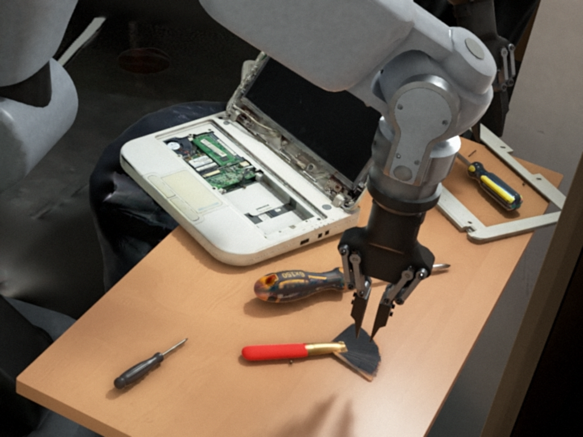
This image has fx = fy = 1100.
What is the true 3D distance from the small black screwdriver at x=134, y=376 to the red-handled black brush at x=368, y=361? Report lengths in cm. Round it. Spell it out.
Twenty-five centimetres.
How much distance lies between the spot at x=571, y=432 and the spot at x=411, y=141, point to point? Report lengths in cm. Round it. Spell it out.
Twenty-seven centimetres.
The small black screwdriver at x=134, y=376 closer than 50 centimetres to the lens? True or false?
False.
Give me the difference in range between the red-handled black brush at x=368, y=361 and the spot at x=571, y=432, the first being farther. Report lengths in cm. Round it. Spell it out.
Thirty centimetres.
